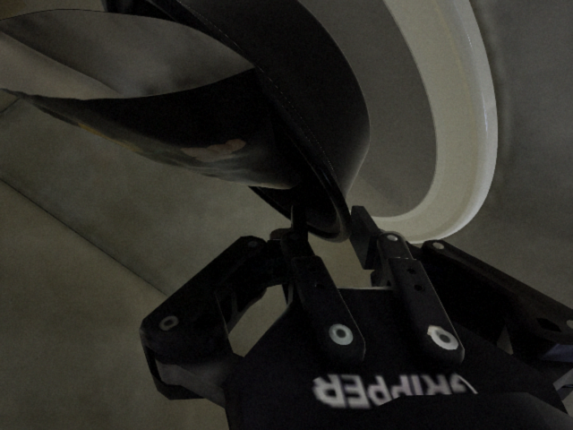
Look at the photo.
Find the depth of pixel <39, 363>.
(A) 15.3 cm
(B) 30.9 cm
A
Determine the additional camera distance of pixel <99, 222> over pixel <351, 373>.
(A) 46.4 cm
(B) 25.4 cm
B
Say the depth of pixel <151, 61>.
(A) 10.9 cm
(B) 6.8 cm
A
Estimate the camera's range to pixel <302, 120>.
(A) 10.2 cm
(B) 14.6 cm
A
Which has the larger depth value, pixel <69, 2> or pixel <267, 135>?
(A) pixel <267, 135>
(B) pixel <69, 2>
B
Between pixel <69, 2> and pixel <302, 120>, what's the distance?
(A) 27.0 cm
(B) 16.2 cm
A
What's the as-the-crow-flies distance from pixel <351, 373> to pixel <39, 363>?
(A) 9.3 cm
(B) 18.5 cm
B
